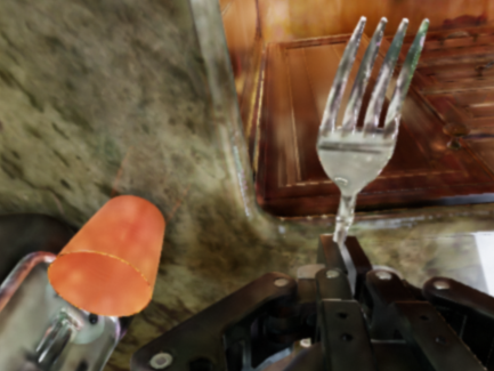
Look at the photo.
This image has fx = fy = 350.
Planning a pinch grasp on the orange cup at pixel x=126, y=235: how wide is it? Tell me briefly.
About 4.0 in across.

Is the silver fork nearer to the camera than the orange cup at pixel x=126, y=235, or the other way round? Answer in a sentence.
That would be the silver fork.

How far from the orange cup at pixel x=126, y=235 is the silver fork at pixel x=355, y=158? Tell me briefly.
Close to 7.7 in.

